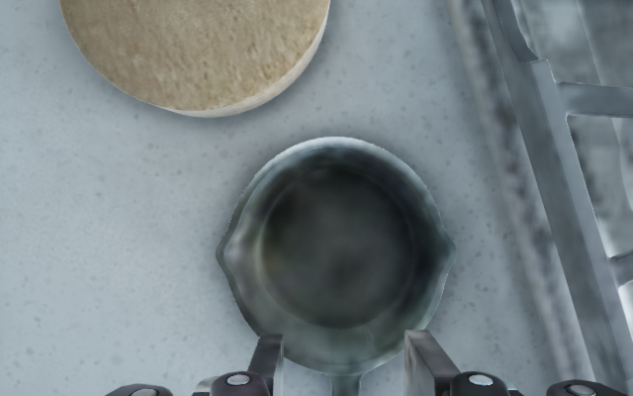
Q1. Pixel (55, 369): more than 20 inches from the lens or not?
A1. No.

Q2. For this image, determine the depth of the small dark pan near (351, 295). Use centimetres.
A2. 22.8 centimetres.

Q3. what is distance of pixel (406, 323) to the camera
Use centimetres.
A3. 21.1 centimetres.

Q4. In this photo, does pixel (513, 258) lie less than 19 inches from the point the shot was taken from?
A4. Yes.

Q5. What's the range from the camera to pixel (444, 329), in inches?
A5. 9.1 inches.

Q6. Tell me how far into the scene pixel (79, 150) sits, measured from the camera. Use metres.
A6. 0.233 metres.

